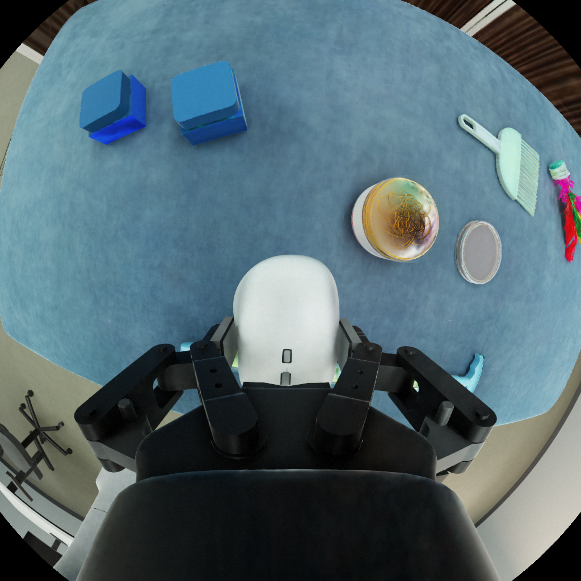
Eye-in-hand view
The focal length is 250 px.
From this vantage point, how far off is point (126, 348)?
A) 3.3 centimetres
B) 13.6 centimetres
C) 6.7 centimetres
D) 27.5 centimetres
D) 27.5 centimetres
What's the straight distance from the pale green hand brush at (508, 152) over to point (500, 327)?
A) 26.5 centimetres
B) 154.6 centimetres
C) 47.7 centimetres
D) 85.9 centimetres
A) 26.5 centimetres
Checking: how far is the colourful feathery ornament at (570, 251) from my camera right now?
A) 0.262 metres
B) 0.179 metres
A) 0.262 metres
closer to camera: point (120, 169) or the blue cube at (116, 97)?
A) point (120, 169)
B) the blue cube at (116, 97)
B) the blue cube at (116, 97)
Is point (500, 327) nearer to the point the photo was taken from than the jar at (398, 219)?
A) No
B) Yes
A) No
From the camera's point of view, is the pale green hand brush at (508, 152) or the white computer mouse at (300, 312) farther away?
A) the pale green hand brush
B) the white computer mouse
A) the pale green hand brush
